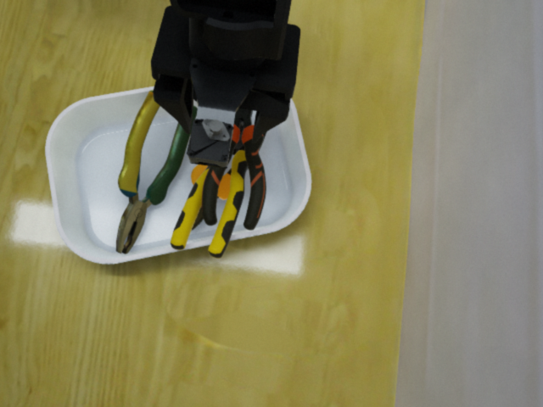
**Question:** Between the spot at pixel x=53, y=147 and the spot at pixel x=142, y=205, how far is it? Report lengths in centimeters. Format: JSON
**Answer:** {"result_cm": 10.1}

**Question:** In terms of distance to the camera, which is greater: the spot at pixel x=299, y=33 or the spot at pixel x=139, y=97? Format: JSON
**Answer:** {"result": "spot at pixel x=139, y=97"}

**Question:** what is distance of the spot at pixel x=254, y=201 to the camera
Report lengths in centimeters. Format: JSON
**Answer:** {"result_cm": 56.8}

